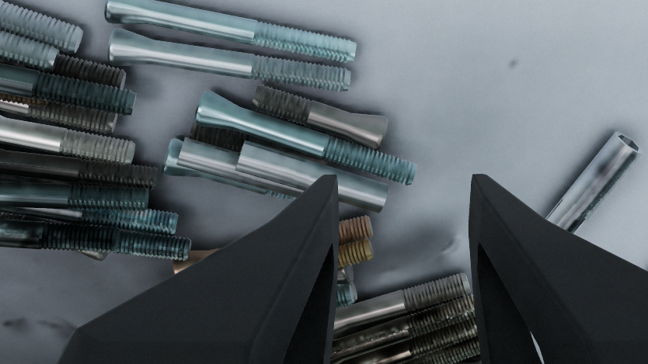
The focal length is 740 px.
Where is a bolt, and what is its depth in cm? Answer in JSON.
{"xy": [95, 170], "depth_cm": 22.1}
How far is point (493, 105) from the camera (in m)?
0.23
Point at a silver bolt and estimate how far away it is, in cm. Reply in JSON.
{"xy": [320, 77], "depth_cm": 21.2}
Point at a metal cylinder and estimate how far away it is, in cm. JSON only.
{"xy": [348, 183], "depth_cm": 21.6}
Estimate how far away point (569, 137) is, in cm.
23.4
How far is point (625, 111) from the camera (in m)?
0.23
